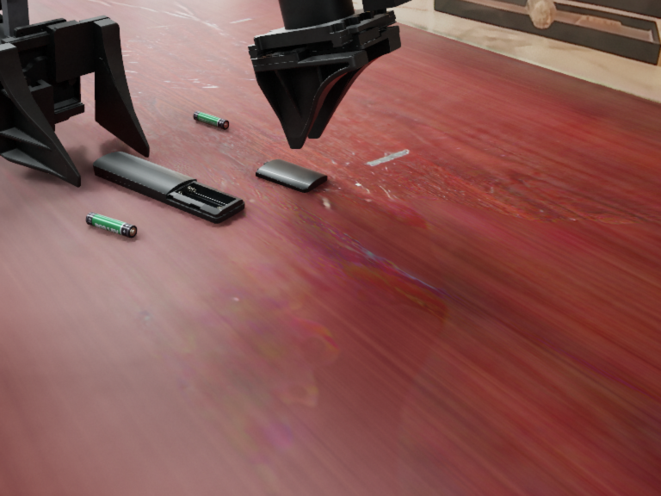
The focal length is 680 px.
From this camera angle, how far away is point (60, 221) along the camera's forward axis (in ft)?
1.768

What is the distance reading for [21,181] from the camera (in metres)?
0.596

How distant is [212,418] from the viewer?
1.200 feet

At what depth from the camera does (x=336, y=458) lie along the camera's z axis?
345 mm

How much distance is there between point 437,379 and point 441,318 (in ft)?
0.194

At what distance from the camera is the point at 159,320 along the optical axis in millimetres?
436

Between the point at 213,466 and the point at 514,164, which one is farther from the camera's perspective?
the point at 514,164

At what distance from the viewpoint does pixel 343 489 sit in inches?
12.97

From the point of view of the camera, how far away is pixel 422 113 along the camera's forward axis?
76.5 cm

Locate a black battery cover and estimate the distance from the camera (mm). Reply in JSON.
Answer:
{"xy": [291, 174], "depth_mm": 605}

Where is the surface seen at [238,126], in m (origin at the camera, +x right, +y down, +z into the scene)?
(-0.097, -0.128, 0.718)

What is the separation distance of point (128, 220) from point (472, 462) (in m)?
0.332

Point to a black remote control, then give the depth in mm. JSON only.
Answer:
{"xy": [200, 201], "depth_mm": 564}

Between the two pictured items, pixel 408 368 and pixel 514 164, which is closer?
pixel 408 368

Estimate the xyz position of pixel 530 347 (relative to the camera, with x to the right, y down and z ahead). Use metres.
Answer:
(0.125, 0.062, 0.424)

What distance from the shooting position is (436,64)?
926 mm

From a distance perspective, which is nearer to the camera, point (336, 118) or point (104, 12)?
point (336, 118)

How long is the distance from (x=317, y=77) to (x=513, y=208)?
0.651 feet

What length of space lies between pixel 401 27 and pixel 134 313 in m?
0.792
